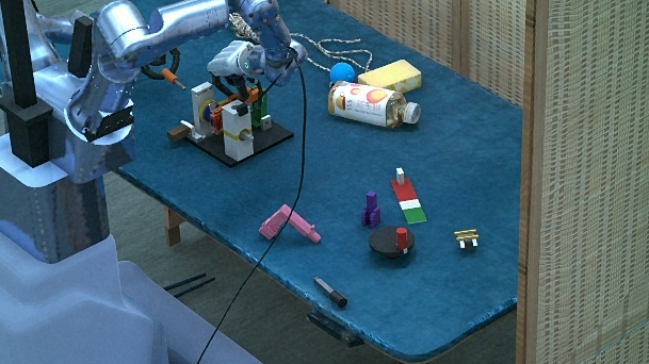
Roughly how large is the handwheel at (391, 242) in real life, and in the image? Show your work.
Actual size ≈ 8.2 cm
Endpoints: (368, 242), (414, 242)
Apparent size = 414 - 368 = 46 px
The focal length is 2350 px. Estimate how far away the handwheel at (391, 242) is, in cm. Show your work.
Depth = focal length · actual size / apparent size = 2350 · 8.2 / 46 = 418.9 cm
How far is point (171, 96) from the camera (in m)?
4.773
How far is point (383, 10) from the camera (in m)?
5.393
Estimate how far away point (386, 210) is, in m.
4.381
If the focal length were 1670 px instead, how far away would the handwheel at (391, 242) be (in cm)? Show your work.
Depth = focal length · actual size / apparent size = 1670 · 8.2 / 46 = 297.7 cm
